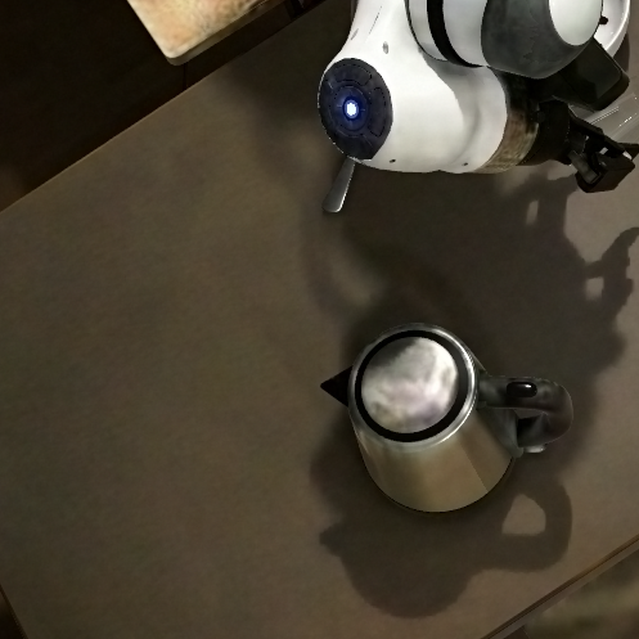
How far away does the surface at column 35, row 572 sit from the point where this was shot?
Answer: 1.32m
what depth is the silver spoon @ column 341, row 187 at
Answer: 1.39m
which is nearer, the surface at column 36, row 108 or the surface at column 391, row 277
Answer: The surface at column 391, row 277
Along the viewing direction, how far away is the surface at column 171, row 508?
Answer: 1.32m
